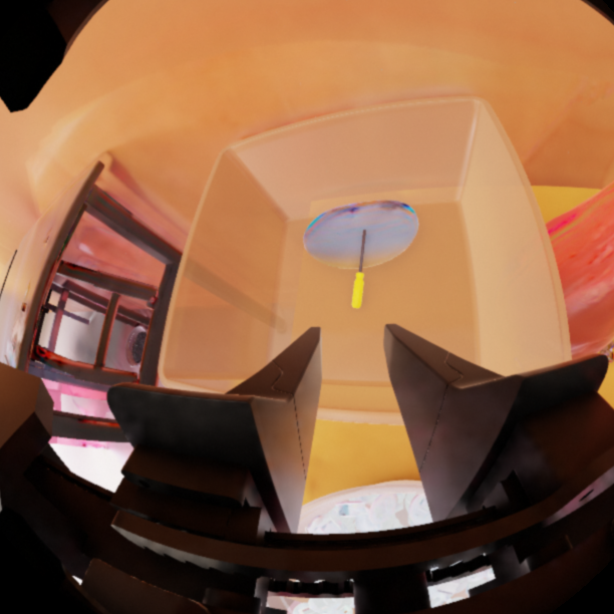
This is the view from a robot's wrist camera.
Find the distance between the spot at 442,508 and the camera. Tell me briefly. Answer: Close to 0.054 metres.
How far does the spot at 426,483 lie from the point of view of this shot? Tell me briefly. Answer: Estimated at 0.064 metres.
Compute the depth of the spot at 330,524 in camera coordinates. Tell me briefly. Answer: Roughly 0.195 metres.
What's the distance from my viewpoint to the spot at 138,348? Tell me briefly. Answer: The camera is 1.153 metres from the spot at 138,348.
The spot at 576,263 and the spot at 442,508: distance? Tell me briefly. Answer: roughly 0.212 metres
